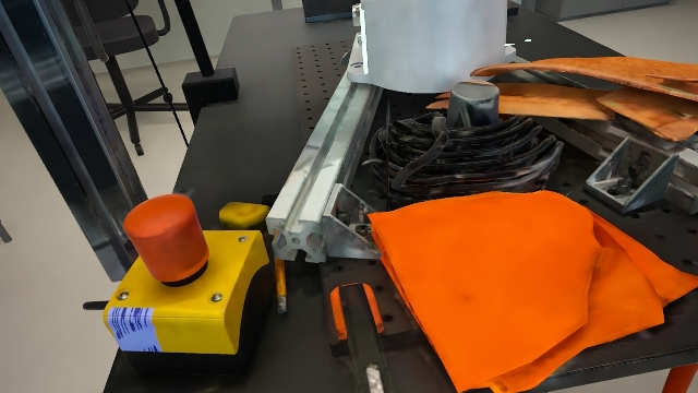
> What width must the gripper clear to close on the yellow emergency stop box at pixel 203,282, in millimeters?
~92 mm.
> Work out how far the clamp at pixel 354,304 is from the camera's viewpoint. (Unit: millimeters)
~260 mm.
> How much distance separates the camera from the orange folded cloth at pixel 505,326, in millimeters?
~257 mm.
